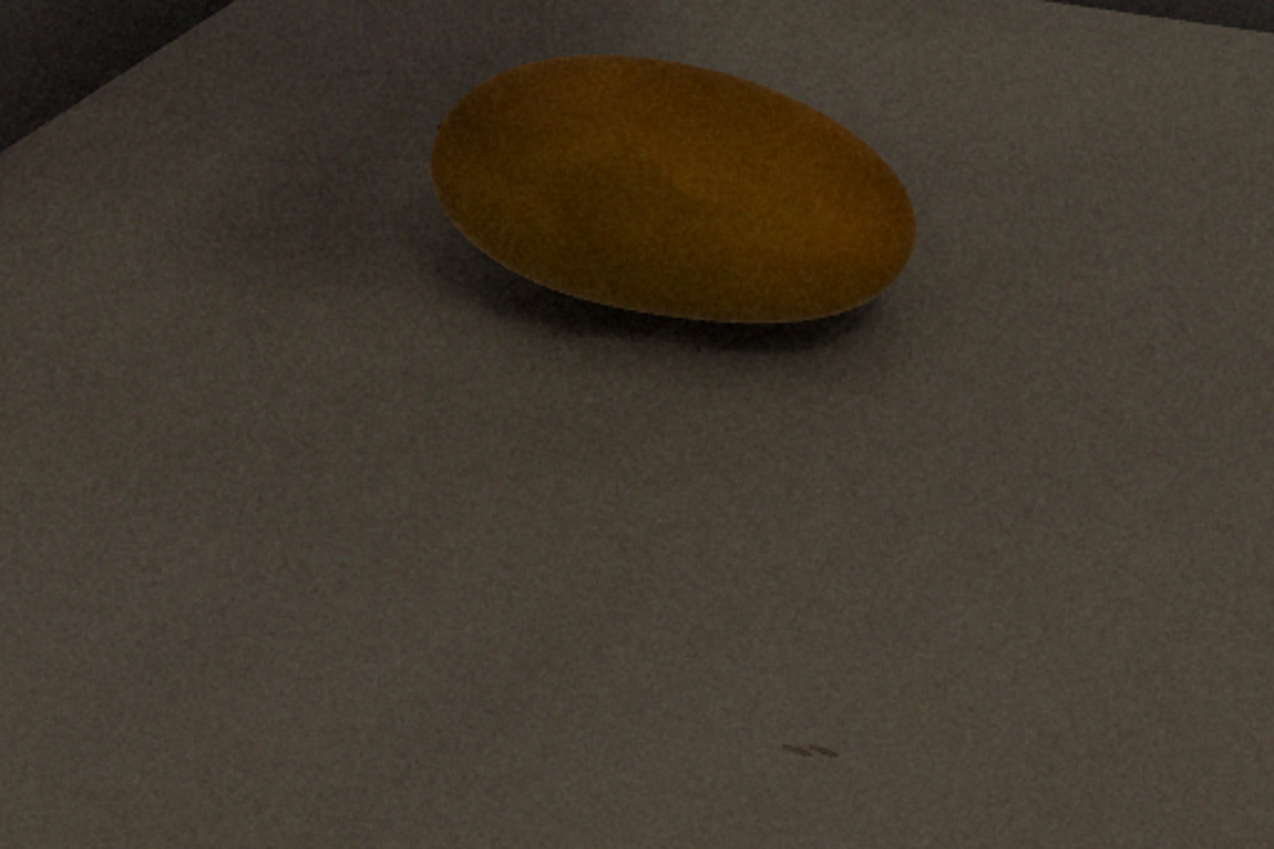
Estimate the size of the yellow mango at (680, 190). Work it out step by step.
Actual span ~ 11.2 cm
Endpoints: (432, 141), (915, 238)
Span in pixels = sqrt((915 - 432)**2 + (238 - 141)**2) = 493 px
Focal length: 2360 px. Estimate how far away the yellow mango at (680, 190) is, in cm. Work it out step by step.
Distance from the camera = focal length * actual span / span in pixels = 2360 * 11.2 / 493 = 53.6 cm
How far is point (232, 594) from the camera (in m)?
0.465
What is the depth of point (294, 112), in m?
0.648
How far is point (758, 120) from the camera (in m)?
0.500
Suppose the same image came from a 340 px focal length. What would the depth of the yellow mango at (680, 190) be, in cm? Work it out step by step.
Distance from the camera = focal length * actual span / span in pixels = 340 * 11.2 / 493 = 7.7 cm
